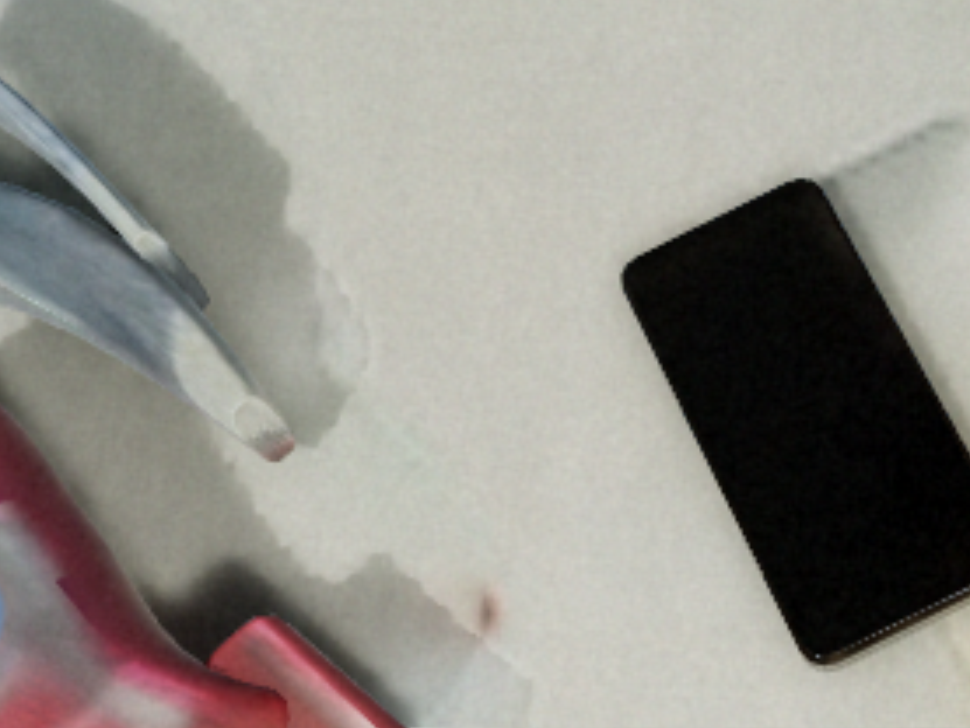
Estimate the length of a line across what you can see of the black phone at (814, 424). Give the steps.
Actual size ≈ 6.8 cm
Endpoints: (712, 475), (924, 370)
Size in the image = √((924 - 712)² + (475 - 370)²) = 237 px
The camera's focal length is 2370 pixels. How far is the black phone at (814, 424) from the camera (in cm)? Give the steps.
Depth = focal length × actual size / size in the image = 2370 × 6.8 / 237 = 68.0 cm
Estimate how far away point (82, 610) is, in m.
0.635
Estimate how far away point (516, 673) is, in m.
0.675
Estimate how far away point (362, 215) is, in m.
0.755
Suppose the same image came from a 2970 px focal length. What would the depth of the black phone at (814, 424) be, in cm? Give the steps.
Depth = focal length × actual size / size in the image = 2970 × 6.8 / 237 = 85.2 cm
